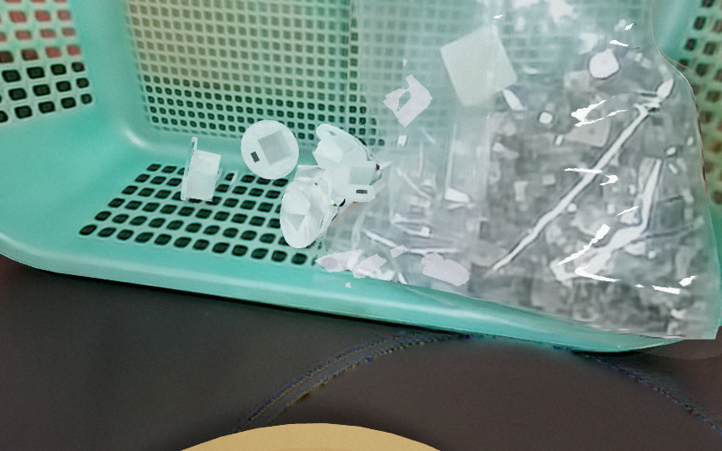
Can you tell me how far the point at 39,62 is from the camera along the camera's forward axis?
0.720 ft

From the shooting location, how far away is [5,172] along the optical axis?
0.215 meters

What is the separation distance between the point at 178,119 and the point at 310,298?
16.9cm

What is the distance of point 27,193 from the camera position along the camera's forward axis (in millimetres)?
219

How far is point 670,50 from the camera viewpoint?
0.178 m

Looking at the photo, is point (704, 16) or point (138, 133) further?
point (138, 133)

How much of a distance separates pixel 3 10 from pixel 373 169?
0.203 meters

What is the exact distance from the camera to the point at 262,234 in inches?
8.36

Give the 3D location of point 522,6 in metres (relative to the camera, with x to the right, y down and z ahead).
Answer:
(0.080, -0.109, 0.184)

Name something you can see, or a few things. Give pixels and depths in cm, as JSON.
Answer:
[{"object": "white housing", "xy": [297, 215], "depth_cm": 21.5}]

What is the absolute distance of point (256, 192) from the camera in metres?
0.239

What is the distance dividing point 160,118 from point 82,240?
0.103m

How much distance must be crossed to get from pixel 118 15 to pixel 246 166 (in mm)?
119

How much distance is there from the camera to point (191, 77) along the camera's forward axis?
256 millimetres

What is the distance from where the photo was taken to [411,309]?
17.9 centimetres

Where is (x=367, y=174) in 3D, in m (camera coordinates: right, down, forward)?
(0.005, -0.031, 0.233)

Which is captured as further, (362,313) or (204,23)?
(204,23)

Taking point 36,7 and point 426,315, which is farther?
point 36,7
